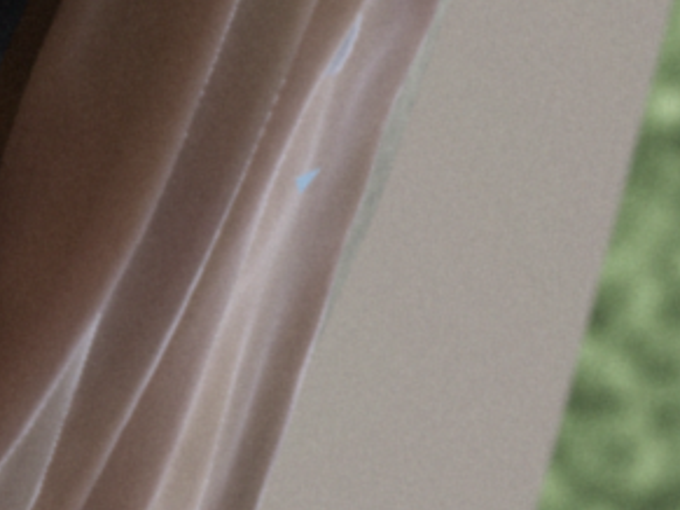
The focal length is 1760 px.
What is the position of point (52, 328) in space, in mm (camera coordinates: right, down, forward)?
(-28, 7, 173)

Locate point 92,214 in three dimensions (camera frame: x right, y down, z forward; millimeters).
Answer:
(-25, -4, 175)

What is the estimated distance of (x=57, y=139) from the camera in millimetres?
169

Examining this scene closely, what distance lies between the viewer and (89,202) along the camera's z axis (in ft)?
0.574

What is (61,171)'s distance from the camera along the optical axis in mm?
171

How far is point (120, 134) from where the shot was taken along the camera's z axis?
0.586 feet

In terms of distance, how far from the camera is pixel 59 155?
17.0cm

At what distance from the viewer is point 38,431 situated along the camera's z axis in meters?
0.198

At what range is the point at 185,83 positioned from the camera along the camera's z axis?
19.0 centimetres

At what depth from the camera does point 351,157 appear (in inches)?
16.09

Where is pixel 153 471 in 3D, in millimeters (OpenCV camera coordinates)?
(-29, 34, 276)

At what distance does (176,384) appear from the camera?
280 mm
